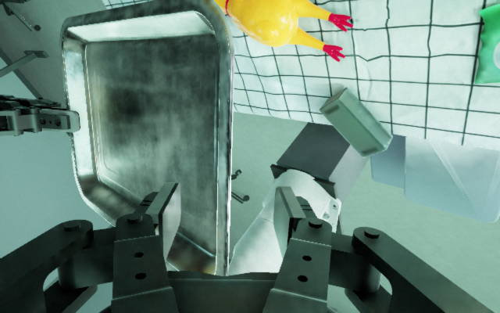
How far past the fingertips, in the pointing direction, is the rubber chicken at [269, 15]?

311 mm.

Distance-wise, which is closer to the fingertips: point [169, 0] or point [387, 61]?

Point [169, 0].

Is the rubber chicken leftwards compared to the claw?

No.

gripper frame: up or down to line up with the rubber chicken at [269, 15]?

Up.

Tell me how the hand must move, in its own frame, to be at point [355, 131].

Right 193 mm; down 29 mm; forward 333 mm.

